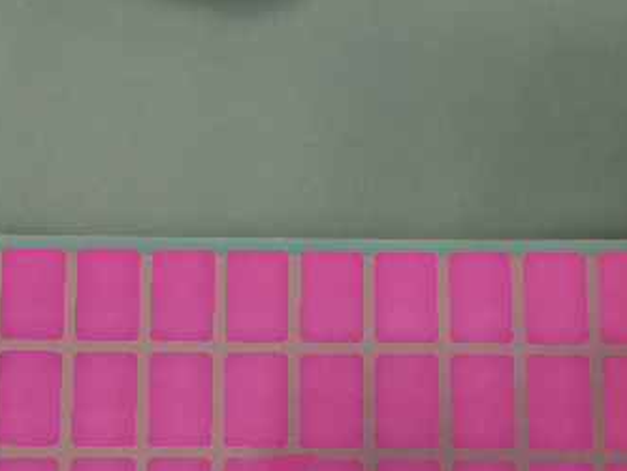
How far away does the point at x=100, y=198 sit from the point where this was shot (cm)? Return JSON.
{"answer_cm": 24.8}
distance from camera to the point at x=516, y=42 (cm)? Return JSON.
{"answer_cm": 26.0}
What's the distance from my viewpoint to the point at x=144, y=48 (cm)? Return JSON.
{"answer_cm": 25.5}
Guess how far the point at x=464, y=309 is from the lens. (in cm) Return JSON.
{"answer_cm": 24.3}
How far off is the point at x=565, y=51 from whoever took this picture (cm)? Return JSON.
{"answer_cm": 26.0}
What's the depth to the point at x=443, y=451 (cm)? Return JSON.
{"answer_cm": 23.7}
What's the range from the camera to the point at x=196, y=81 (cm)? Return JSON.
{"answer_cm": 25.4}
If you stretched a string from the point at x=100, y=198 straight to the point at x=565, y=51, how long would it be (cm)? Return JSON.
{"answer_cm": 10.4}
